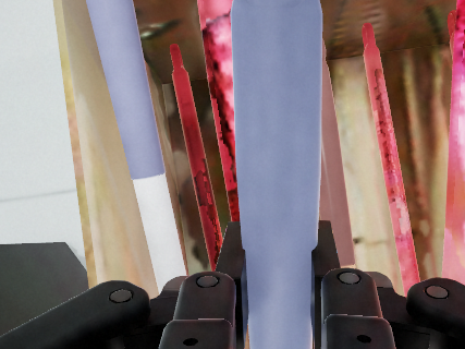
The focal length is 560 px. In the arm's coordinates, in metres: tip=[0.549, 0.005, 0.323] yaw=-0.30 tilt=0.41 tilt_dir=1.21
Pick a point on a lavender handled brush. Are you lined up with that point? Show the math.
Lavender handled brush: at (117, 63)
Going straight down, the gripper lands at: (273, 240)
Error right in the picture ≈ -0.074 m
Error up in the picture ≈ 0.085 m
Picture right, in the arm's axes = (cos(yaw), sin(yaw)) = (cos(-0.30), sin(-0.30)) = (0.955, -0.296)
Picture up, in the arm's axes = (-sin(yaw), cos(yaw)) = (0.296, 0.955)
Move = error right × picture right + error up × picture up = -0.074 × (0.955, -0.296) + 0.085 × (0.296, 0.955) = (-0.046, 0.103) m
Goal = tip + move = (0.549, 0.005) + (-0.046, 0.103) = (0.503, 0.108) m
Length of the move = √((-0.046)² + 0.103²) = 0.113 m
Lined up (within 0.02 m)? 0.113 ≥ 0.02, so no
